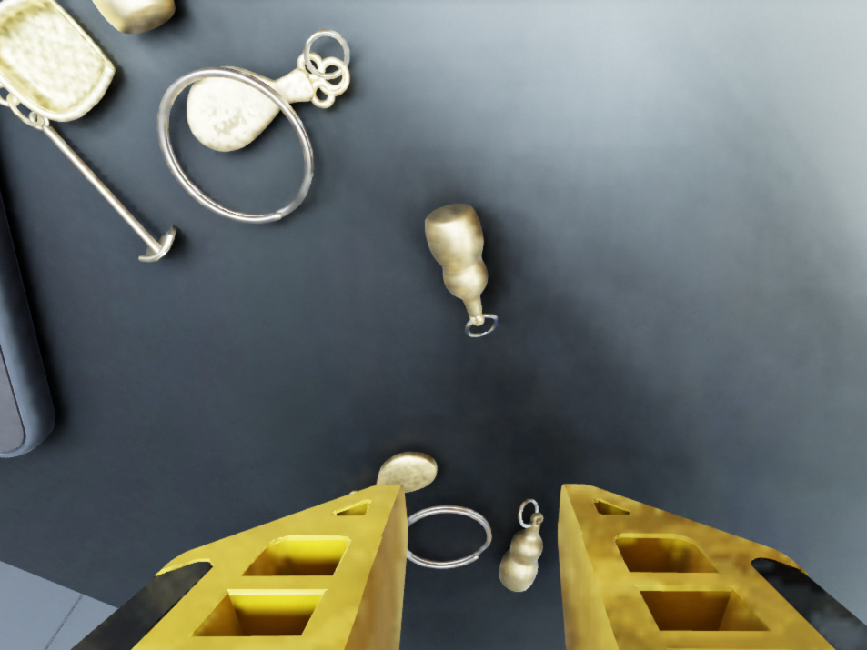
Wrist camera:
teleop check: sideways distance from claw to the silver split ring @ (411, 557) (inches)?
Estimate: 0.9 in left.
Left or right of the claw is the brass charm @ (420, 472)?
Left, no doubt.
Required end-effector translation to the brass gourd charm @ (461, 261) (inches)?
It needs 0.2 in left, 1.3 in up and 1.2 in forward.
For alignment with point (192, 546), is a rightward move of the end effector required? Return a boolean.
false
how much to move the arm left or right and up or down so it lines up with point (121, 5)
Give it in inches.
That's 2.2 in left and 3.0 in up.
Could you tell me how far to the left or right point (549, 607) is from the fingers (inches)?
From here, 0.9 in right.
vertical distance from gripper axis to point (192, 546) (tool frame) (inches)?
A correction of 2.3 in down.
